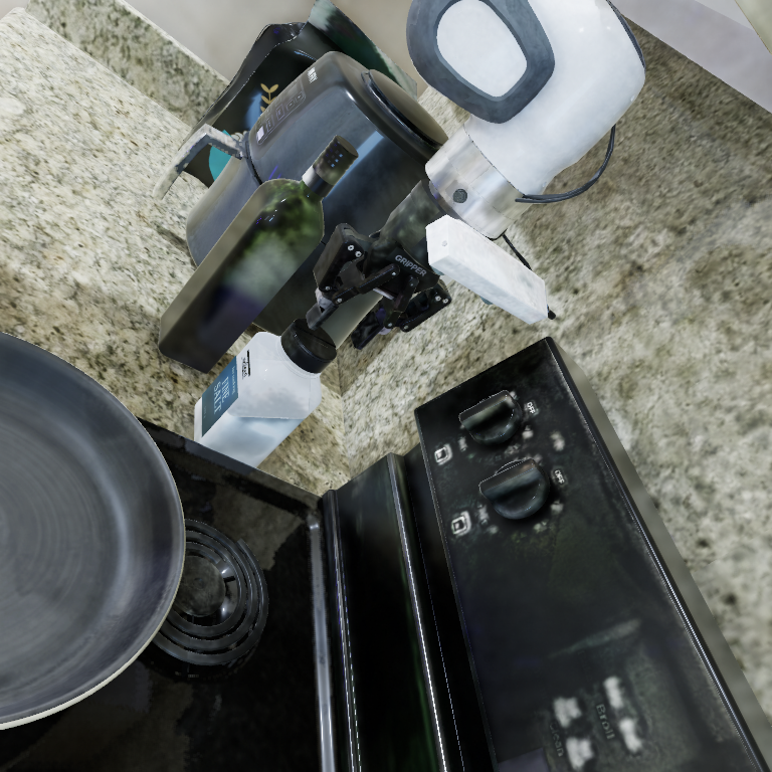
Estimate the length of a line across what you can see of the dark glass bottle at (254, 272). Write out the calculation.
Physical span ~ 8.9 cm
Endpoints: (216, 243), (278, 290)
Apparent span = sqrt((278 - 216)**2 + (290 - 243)**2) = 78 px
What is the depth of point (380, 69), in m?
1.05
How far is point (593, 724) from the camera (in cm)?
38.4
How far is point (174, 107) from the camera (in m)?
1.19
